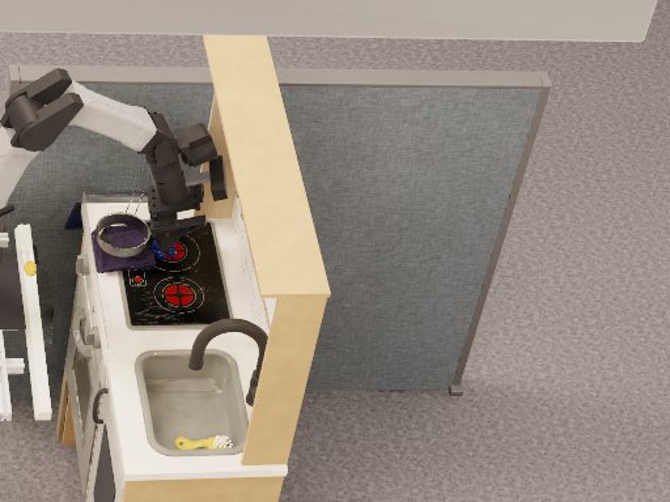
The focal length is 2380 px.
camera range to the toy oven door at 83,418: 4.5 meters.
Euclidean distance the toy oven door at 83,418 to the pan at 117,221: 0.4 meters.
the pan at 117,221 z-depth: 4.4 meters.
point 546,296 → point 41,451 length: 1.3 meters.
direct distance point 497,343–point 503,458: 0.3 meters.
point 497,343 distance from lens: 5.3 meters.
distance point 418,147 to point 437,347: 0.6 meters.
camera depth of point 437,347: 5.1 meters.
